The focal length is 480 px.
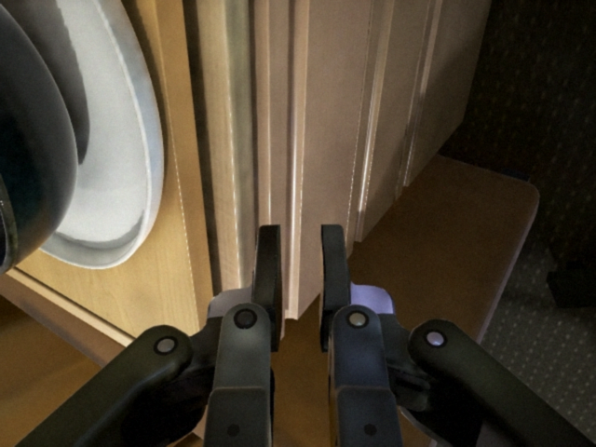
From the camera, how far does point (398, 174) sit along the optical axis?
593 millimetres

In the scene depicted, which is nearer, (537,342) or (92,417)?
(92,417)

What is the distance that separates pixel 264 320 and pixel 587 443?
0.235 ft

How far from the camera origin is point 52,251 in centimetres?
36.1

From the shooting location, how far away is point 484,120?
89.0 cm

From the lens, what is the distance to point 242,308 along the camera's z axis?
0.122 m

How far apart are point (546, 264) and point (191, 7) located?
92.9 cm

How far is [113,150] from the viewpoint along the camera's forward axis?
272mm

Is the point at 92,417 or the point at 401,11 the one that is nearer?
the point at 92,417

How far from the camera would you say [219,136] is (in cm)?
27.8

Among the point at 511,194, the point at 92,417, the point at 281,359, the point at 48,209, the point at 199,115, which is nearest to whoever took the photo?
the point at 92,417

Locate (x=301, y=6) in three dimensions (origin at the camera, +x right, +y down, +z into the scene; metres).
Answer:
(0.002, -0.130, 0.288)

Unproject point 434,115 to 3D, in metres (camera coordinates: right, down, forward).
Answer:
(0.181, -0.143, 0.642)

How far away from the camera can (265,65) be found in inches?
10.72

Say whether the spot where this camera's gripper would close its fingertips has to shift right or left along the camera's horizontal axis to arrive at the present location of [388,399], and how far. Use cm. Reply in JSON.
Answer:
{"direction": "right", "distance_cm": 1.7}

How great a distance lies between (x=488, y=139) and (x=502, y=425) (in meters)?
0.887

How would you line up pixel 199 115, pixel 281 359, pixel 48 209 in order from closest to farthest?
pixel 48 209
pixel 199 115
pixel 281 359

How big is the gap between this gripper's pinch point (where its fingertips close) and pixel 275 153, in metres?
0.158

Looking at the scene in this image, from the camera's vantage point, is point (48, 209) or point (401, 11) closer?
point (48, 209)

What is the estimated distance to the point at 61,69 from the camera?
0.855ft

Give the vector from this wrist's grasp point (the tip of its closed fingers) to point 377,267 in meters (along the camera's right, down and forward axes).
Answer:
(0.104, 0.051, 0.476)

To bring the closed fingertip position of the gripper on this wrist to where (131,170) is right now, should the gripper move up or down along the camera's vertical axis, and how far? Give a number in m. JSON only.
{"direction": "up", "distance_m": 0.037}

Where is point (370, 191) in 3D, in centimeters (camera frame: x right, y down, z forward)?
(7.7, -3.4, 51.3)

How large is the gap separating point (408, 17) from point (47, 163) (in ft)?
1.116

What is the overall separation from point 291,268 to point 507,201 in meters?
0.506

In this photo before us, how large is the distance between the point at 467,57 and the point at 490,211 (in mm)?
235

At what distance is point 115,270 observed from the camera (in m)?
0.364
